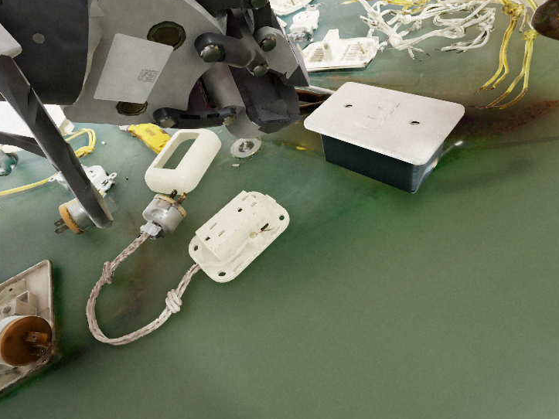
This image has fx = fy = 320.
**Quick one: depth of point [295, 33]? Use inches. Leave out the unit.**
20

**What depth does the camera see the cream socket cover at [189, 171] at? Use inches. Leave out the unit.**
14

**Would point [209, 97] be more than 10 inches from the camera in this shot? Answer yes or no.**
No.

